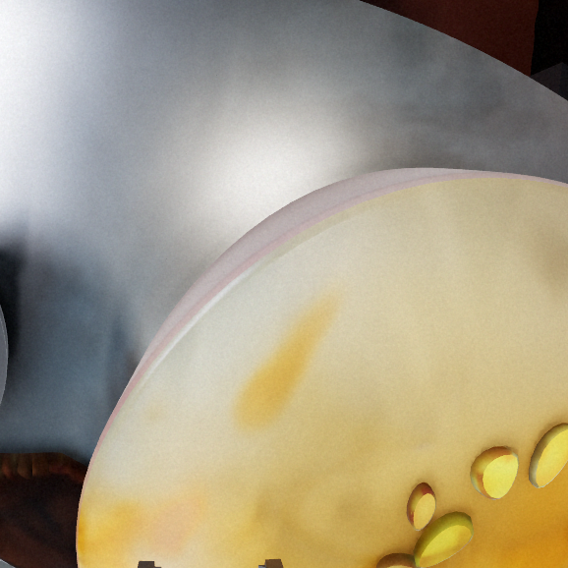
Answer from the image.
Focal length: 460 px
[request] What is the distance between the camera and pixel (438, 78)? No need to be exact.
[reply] about 8 inches
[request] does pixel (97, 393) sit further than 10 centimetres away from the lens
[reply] yes
